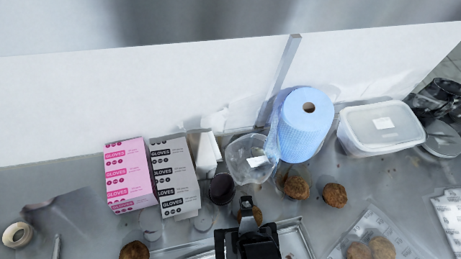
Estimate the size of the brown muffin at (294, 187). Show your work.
Real span ≈ 7.5 cm
Edges: (283, 187), (309, 187)
Span in pixels = 309 − 283 = 26 px
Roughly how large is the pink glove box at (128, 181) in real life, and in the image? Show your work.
Real span ≈ 21.0 cm
Edges: (121, 141), (134, 209)
Span in pixels = √((134 − 121)² + (209 − 141)²) = 69 px
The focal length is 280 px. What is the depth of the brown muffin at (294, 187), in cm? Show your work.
Depth = focal length × real span / span in pixels = 280 × 7.5 / 26 = 80.8 cm
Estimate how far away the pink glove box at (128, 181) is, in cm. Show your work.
Depth = focal length × real span / span in pixels = 280 × 21.0 / 69 = 85.2 cm
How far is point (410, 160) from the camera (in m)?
0.991
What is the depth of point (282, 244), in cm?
78.6
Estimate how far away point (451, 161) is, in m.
1.006
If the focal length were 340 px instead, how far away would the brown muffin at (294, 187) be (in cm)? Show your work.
Depth = focal length × real span / span in pixels = 340 × 7.5 / 26 = 98.1 cm
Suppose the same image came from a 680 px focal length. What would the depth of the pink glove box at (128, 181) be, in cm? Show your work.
Depth = focal length × real span / span in pixels = 680 × 21.0 / 69 = 207.0 cm
